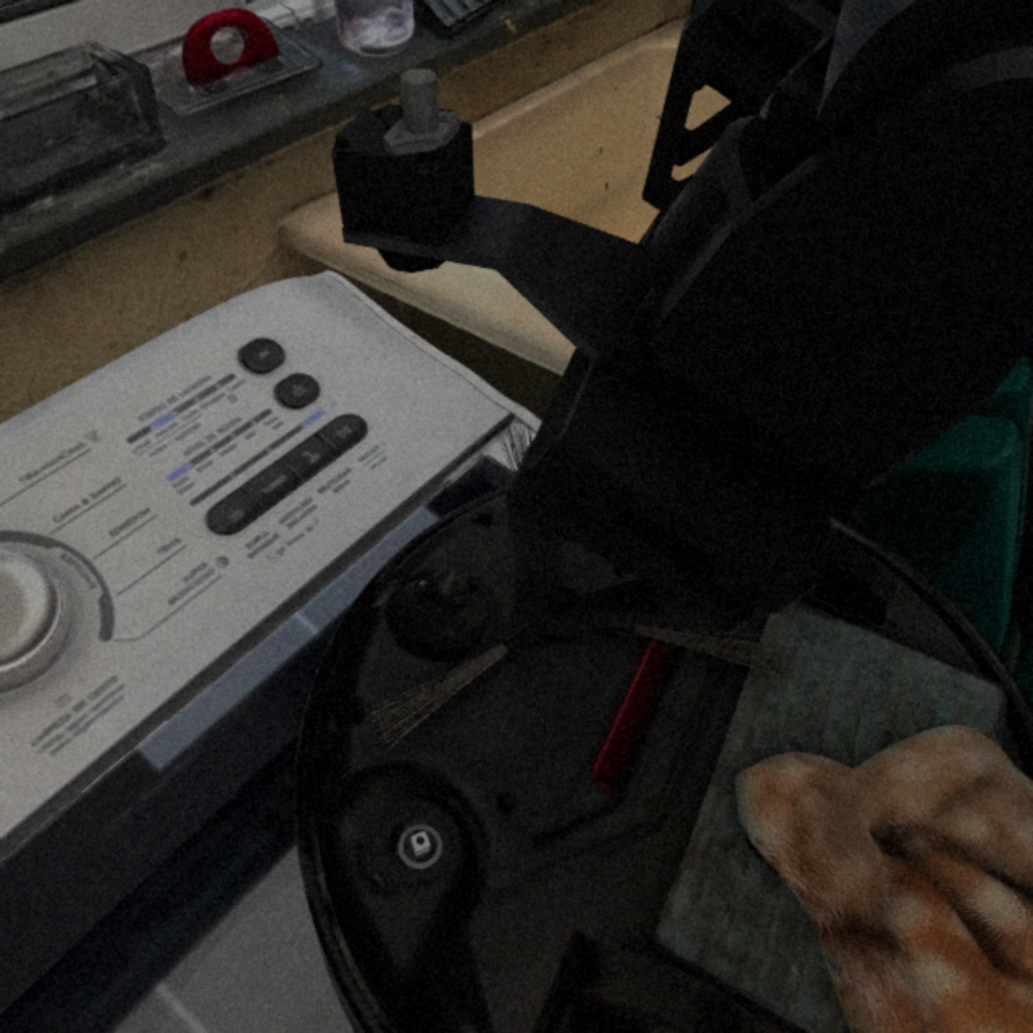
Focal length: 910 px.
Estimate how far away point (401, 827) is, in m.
0.312
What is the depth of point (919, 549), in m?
0.990
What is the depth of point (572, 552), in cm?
39.1
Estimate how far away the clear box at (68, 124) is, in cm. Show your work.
Real size ≈ 7.9 cm
Opposite edges: (45, 55), (89, 185)
Size in pixels = √((89 − 45)² + (185 − 55)²) = 137 px
Depth = focal length × real size ÷ size in pixels = 910 × 7.9 ÷ 137 = 52.5 cm
